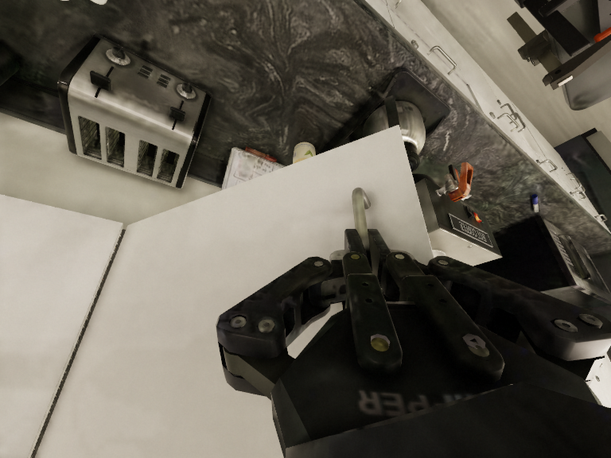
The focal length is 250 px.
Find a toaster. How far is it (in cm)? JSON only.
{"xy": [116, 101], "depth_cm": 51.9}
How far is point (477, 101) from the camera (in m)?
0.821
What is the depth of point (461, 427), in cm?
3.4
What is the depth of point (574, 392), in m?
0.062
